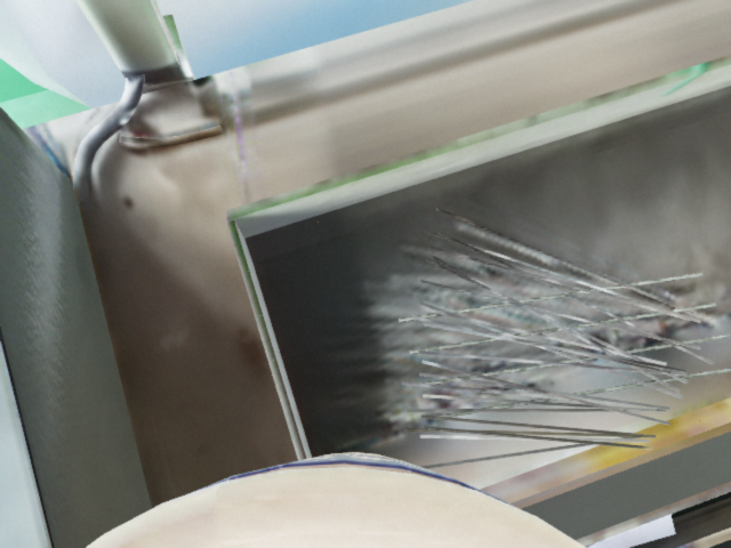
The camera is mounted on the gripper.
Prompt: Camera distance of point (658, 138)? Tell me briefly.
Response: 33.3 cm.

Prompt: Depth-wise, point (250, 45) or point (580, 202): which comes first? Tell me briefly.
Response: Point (580, 202) is nearer the lens.

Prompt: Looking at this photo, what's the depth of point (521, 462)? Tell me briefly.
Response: 29.8 cm from the camera.

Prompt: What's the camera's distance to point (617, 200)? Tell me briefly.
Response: It's roughly 32.5 cm from the lens.

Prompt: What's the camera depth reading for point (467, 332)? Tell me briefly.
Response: 30.4 cm from the camera.

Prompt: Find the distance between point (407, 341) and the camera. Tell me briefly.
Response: Maybe 30.8 cm.

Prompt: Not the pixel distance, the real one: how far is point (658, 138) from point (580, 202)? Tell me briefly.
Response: It's about 4.8 cm.

